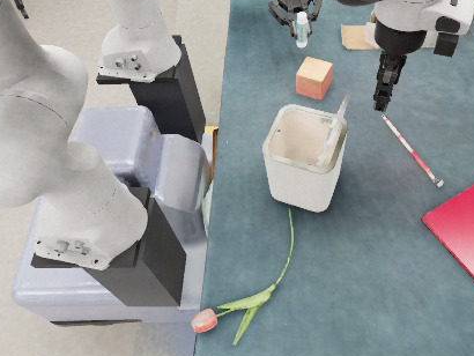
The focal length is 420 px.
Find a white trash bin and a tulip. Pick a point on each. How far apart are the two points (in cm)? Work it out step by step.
White trash bin: pixel (313, 139), depth ≈ 88.5 cm
Tulip: pixel (210, 321), depth ≈ 72.1 cm
Difference in the image plane ≈ 37.2 cm
Depth difference = 88.5 - 72.1 = 16.4 cm
Total distance = √(difference in the image plane² + depth difference²) = √(37.2² + 16.4²) = 40.7 cm
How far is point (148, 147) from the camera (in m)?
1.037
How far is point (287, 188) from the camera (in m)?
0.823
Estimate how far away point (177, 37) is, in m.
1.188
